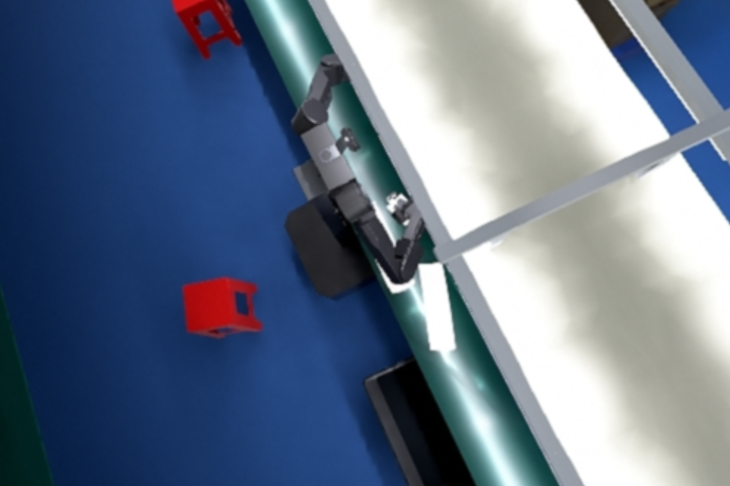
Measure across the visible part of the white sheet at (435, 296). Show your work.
Real span ≈ 40.3 cm
Endpoints: (431, 263), (443, 350)
Span in the image = sqrt((443 - 431)^2 + (350 - 263)^2) = 88 px
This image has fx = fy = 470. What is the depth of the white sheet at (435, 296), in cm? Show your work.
Distance = focal length * real span / span in the image = 470 * 40.3 / 88 = 215.2 cm
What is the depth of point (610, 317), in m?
1.237
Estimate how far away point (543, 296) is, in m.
1.275
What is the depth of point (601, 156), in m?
1.310
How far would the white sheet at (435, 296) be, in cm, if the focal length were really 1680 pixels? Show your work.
Distance = focal length * real span / span in the image = 1680 * 40.3 / 88 = 769.4 cm
